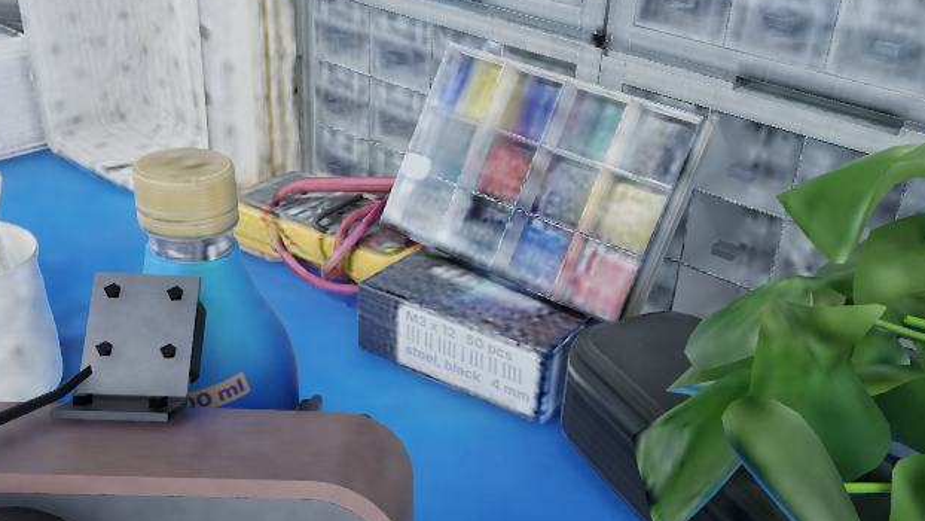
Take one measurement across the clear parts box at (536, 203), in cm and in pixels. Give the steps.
Physical span ≈ 13.0 cm
Edges: (507, 281), (584, 82)
Span in pixels = √((584 - 507)² + (281 - 82)²) = 213 px
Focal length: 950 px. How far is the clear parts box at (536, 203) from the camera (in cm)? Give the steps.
Depth = focal length · physical span / span in pixels = 950 · 13.0 / 213 = 58.0 cm
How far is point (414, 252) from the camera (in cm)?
65.0
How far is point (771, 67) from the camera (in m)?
0.54
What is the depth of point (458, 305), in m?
0.59
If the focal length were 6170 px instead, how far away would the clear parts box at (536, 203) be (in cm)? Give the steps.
Depth = focal length · physical span / span in pixels = 6170 · 13.0 / 213 = 376.6 cm
